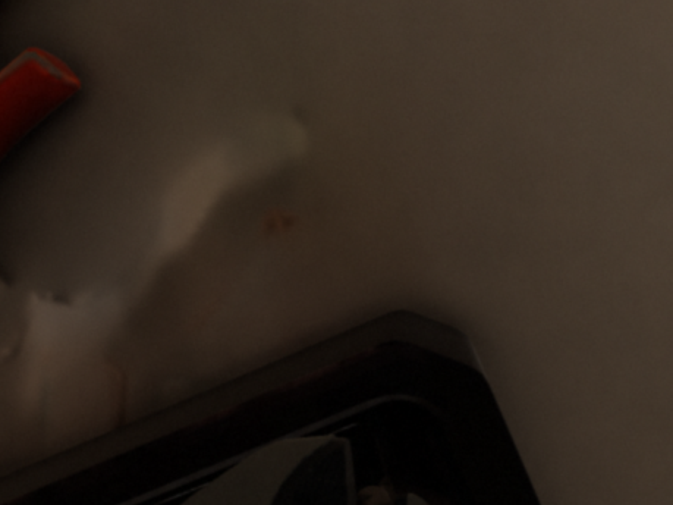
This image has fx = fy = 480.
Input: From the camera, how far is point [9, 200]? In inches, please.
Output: Roughly 7.5in from the viewpoint.
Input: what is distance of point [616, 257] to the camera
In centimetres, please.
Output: 15.4cm.
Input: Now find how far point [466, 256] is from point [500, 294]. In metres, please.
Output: Approximately 0.018m.
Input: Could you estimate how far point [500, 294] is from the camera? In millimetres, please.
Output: That's 162mm.
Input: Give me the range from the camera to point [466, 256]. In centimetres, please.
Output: 16.3cm from the camera.
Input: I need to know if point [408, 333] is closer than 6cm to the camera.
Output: No.
